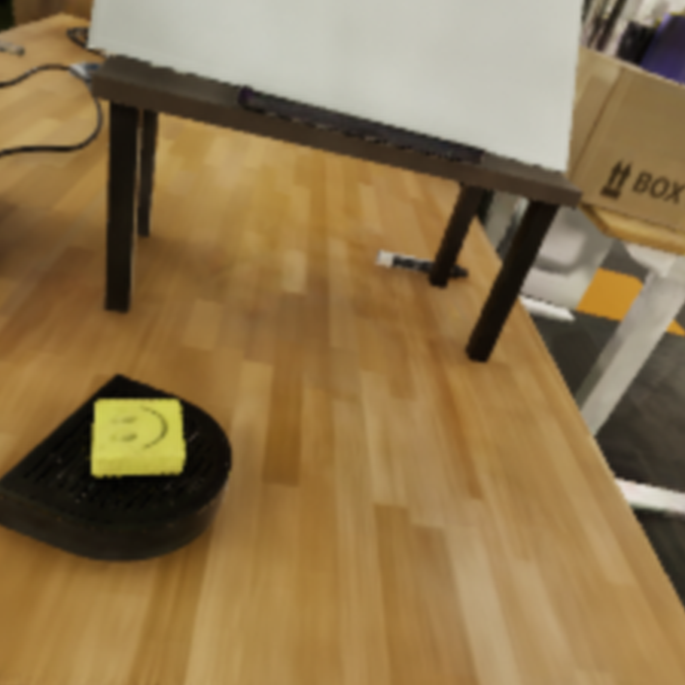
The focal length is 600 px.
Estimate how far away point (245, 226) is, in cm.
74.6
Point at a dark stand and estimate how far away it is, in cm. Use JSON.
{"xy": [159, 92], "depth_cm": 42.1}
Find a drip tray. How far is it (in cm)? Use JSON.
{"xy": [65, 439], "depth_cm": 36.3}
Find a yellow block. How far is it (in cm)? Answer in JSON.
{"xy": [117, 458], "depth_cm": 33.5}
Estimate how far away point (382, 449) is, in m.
0.479
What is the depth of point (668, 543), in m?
1.613
